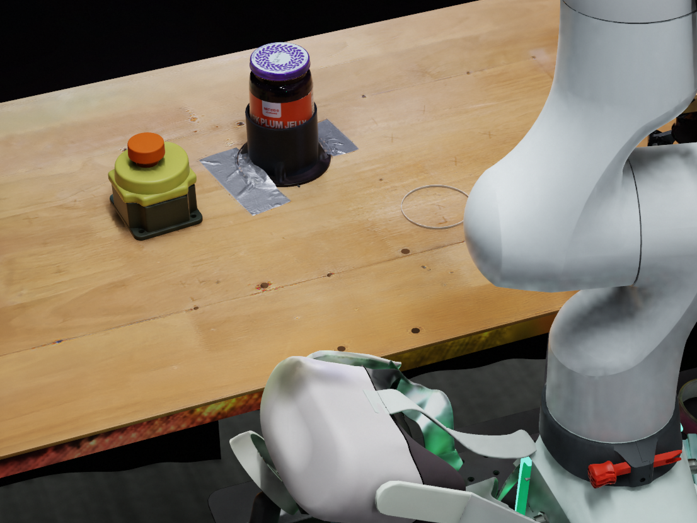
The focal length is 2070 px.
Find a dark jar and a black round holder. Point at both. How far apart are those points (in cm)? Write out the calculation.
Dark jar: at (275, 109), depth ≈ 226.5 cm
Black round holder: at (292, 149), depth ≈ 229.6 cm
Difference in the image plane ≈ 4.5 cm
Depth difference = 229.6 - 226.5 = 3.1 cm
Distance = √(difference in the image plane² + depth difference²) = √(4.5² + 3.1²) = 5.5 cm
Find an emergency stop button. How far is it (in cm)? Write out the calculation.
Pixel: (139, 186)
Edge pixels: (137, 134), (166, 233)
Apparent size = √((166 - 137)² + (233 - 134)²) = 103 px
Actual size ≈ 11.1 cm
Distance = focal length × actual size / apparent size = 2070 × 11.1 / 103 = 223.1 cm
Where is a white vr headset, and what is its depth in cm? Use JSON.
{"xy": [348, 462], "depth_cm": 167.4}
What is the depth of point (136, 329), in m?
2.116
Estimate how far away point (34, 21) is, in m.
2.696
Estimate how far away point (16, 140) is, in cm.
237.9
